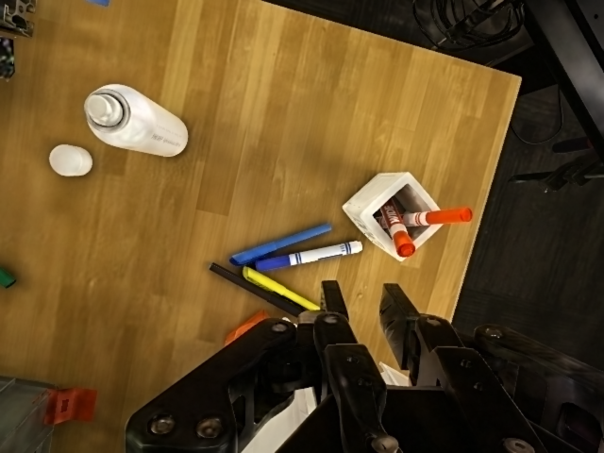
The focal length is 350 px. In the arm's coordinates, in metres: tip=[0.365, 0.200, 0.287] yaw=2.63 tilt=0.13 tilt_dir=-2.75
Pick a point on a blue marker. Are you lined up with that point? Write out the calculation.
Blue marker: pixel (327, 226)
Spot straight below the gripper: (301, 223)
Offset right in the image ≈ 0.031 m
Offset up in the image ≈ -0.002 m
Image right, in the arm's axes = (cos(yaw), sin(yaw)) = (cos(2.63), sin(2.63)) = (-0.872, 0.490)
Image up, in the arm's axes = (-sin(yaw), cos(yaw)) = (-0.490, -0.872)
Move = offset right × image right + offset up × image up = 0.031 × (-0.872, 0.490) + (-0.002) × (-0.490, -0.872) = (-0.026, 0.017) m
New position = tip + move = (0.365, 0.200) + (-0.026, 0.017) = (0.339, 0.217) m
Distance to move = √((-0.026)² + 0.017²) = 0.031 m
Lined up (within 0.02 m)? 0.031 ≥ 0.02, so no
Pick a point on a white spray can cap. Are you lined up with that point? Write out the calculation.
White spray can cap: pixel (69, 159)
Spot straight below the gripper: (301, 223)
Offset right in the image ≈ -0.263 m
Offset up in the image ≈ 0.070 m
Image right, in the arm's axes = (cos(yaw), sin(yaw)) = (cos(2.63), sin(2.63)) = (-0.872, 0.490)
Image up, in the arm's axes = (-sin(yaw), cos(yaw)) = (-0.490, -0.872)
Move = offset right × image right + offset up × image up = -0.263 × (-0.872, 0.490) + 0.070 × (-0.490, -0.872) = (0.195, -0.190) m
New position = tip + move = (0.365, 0.200) + (0.195, -0.190) = (0.560, 0.010) m
Distance to move = √(0.195² + (-0.190)²) = 0.272 m
Lined up (within 0.02 m)? 0.272 ≥ 0.02, so no
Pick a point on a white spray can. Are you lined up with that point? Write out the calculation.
White spray can: pixel (122, 104)
Spot straight below the gripper: (301, 223)
Offset right in the image ≈ -0.153 m
Offset up in the image ≈ 0.108 m
Image right, in the arm's axes = (cos(yaw), sin(yaw)) = (cos(2.63), sin(2.63)) = (-0.872, 0.490)
Image up, in the arm's axes = (-sin(yaw), cos(yaw)) = (-0.490, -0.872)
Move = offset right × image right + offset up × image up = -0.153 × (-0.872, 0.490) + 0.108 × (-0.490, -0.872) = (0.080, -0.169) m
New position = tip + move = (0.365, 0.200) + (0.080, -0.169) = (0.445, 0.031) m
Distance to move = √(0.080² + (-0.169)²) = 0.187 m
Lined up (within 0.02 m)? 0.187 ≥ 0.02, so no
